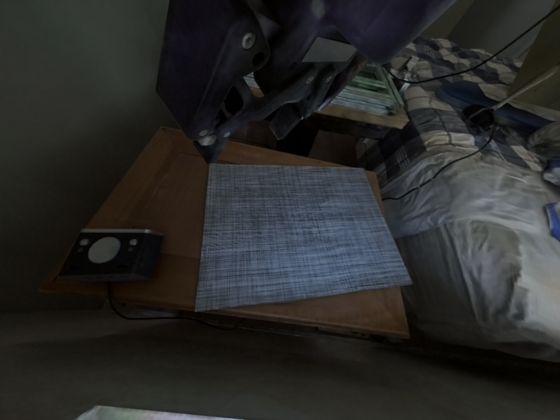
From the viewpoint of this photo, the grey placemat at pixel <269, 210> is 40.5cm away.
Between the power cord at pixel <188, 318> and the point at <21, 244>, the one more in the foreground is the power cord at pixel <188, 318>.
Out of the point at <263, 172> and the point at <373, 355>, the one further from the camera is the point at <373, 355>.
The straight-line distance between the point at <373, 355> and the grey placemat at pixel <269, 210> is 61.2cm.
The point at <516, 292> sits 37.9cm from the camera.
As for the point at <174, 183> and the point at <494, 219>, the farther away is the point at <494, 219>.
Seen from the camera, the point at <360, 360> lies at a depth of 47.6cm.
Going straight from the point at <516, 292> to the power cord at pixel <188, 318> covers 71.6cm.
